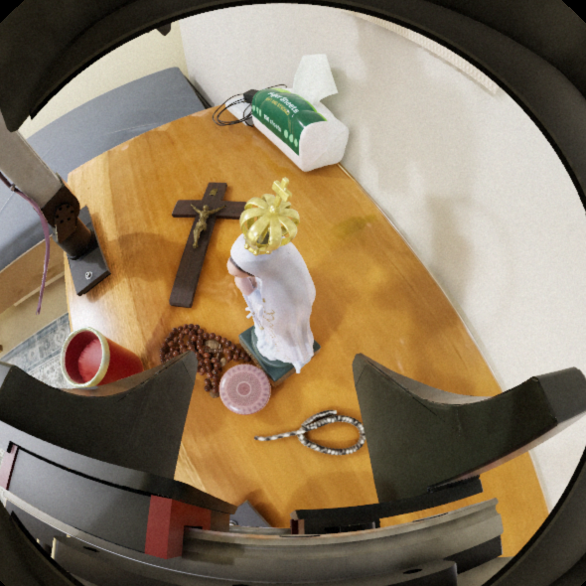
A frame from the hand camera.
Question: Which sits in front relative to the camera, the grey looped cord at <326, 449> or the dark wooden crucifix at <195, 256>?
Answer: The grey looped cord

Question: Out of the spot at pixel <443, 335> and the spot at pixel <23, 462>, which is closer in?
Answer: The spot at pixel <23, 462>

Question: what is distance of the brown bead rosary at <211, 344> to the camera
Answer: 38cm

Question: How far from the camera would you say the spot at pixel <397, 357> is?
Answer: 38cm

Question: Which of these is closer to the viewer: the spot at pixel <275, 315> or the spot at pixel <342, 298>?
Answer: The spot at pixel <275, 315>

Question: Work out how far the spot at pixel <60, 278> is from the camera's viewpoint.
Answer: 140cm

